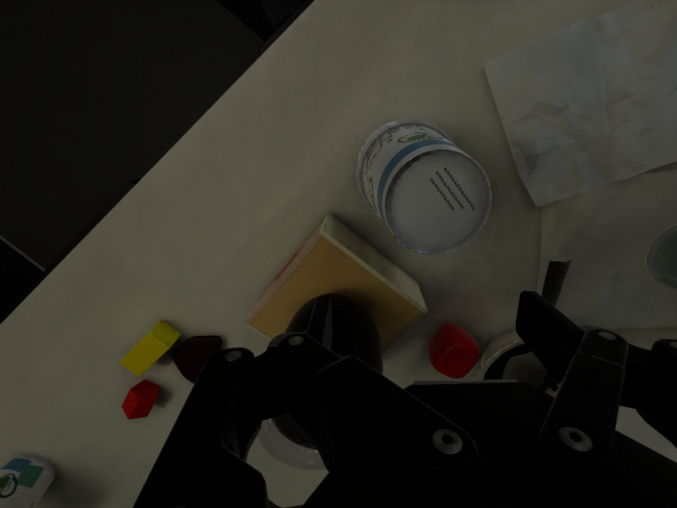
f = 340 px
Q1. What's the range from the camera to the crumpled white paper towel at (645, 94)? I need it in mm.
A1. 295 mm

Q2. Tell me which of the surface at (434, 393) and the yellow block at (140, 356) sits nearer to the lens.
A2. the surface at (434, 393)

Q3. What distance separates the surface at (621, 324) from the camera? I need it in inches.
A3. 15.2 in

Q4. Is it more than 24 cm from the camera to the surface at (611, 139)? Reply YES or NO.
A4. YES

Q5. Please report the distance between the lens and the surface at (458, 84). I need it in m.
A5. 0.307 m

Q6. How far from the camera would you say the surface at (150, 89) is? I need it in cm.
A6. 108.3 cm

